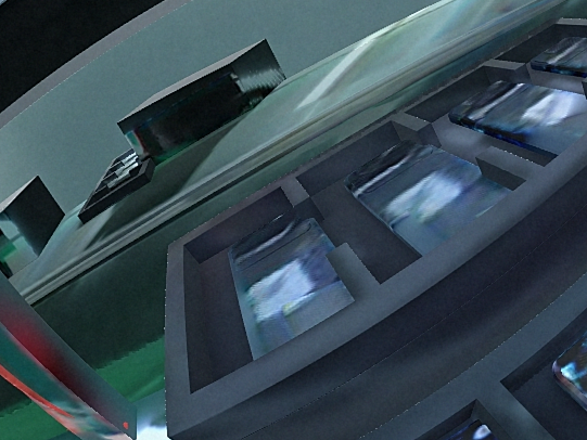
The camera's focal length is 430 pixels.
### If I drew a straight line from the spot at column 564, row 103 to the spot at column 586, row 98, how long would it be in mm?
19 millimeters

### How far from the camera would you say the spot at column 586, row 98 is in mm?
261 millimeters

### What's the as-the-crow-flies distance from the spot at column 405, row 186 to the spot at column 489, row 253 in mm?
117 millimeters

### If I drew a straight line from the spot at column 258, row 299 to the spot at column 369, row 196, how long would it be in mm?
113 millimeters

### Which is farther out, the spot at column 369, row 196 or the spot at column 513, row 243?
The spot at column 369, row 196

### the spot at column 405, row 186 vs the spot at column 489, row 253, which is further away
The spot at column 405, row 186

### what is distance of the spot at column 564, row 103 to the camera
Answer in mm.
274 millimeters

